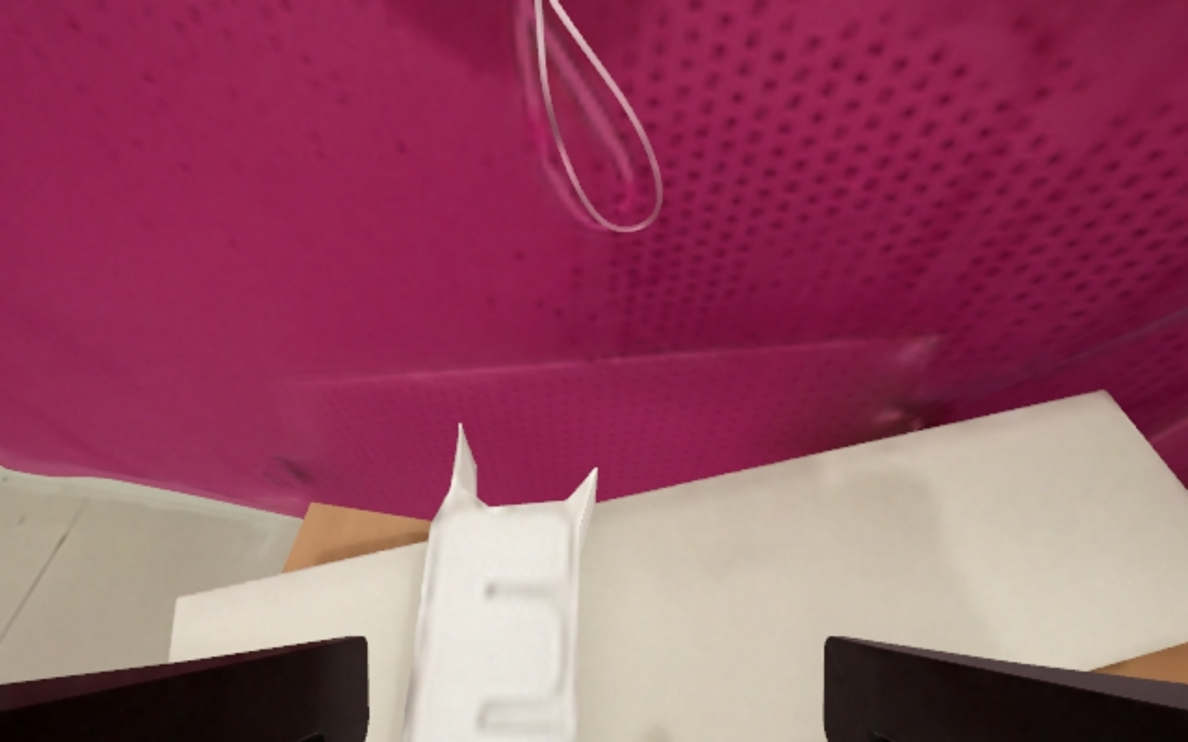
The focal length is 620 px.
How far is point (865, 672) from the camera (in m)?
0.076
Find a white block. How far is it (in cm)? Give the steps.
Pixel: (472, 627)
Edge pixels: (423, 581), (578, 593)
Span in the image = √((578 - 423)² + (593 - 581)²) = 155 px
Actual span ≈ 3.3 cm
Depth = focal length × actual span / span in the image = 620 × 3.3 / 155 = 13.2 cm
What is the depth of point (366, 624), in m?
0.150
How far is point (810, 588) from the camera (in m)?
0.155
